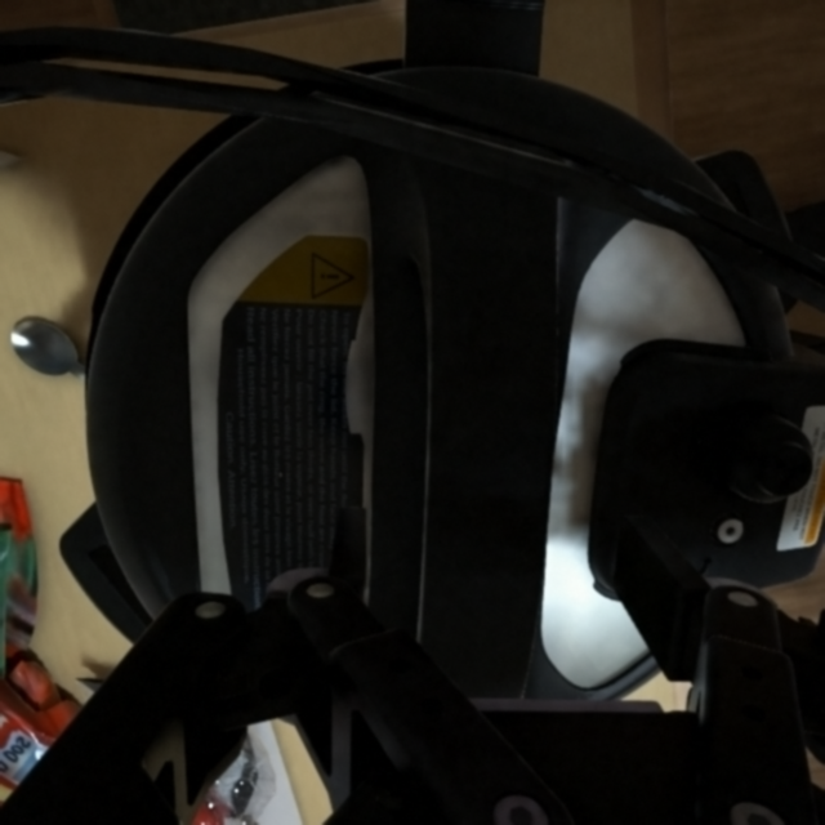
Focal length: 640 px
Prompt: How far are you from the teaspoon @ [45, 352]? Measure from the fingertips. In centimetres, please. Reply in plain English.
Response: The teaspoon @ [45, 352] lies roughly 41.9 centimetres from the fingertips.

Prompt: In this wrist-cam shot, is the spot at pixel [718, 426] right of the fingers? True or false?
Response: True

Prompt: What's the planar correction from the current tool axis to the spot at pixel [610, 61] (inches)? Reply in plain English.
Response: Aligning the claw with the spot at pixel [610, 61] in the gripper's own frame takes 5.0 inches right and 7.7 inches up.

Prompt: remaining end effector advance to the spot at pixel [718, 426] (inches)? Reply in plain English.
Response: The fingertips would come level with the spot at pixel [718, 426] after a forward move of 1.6 inches.

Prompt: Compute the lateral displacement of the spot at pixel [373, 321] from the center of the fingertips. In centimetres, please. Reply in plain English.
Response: Lining my fingers up with the spot at pixel [373, 321] takes a sideways move of 3.1 centimetres left.

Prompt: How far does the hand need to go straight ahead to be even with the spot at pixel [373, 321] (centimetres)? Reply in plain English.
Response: Only counting the approach direction, the spot at pixel [373, 321] is forward of the fingertip plane by 4.9 centimetres.

